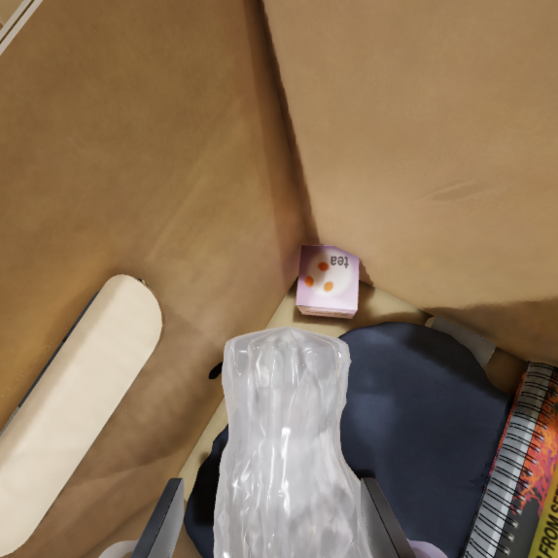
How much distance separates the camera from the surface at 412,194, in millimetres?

122 millimetres

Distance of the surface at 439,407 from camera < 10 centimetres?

no

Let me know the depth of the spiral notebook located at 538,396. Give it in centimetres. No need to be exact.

18 centimetres

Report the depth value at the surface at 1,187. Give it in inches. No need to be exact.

2 inches

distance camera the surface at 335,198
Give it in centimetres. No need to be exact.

16 centimetres

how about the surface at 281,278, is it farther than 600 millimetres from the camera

no

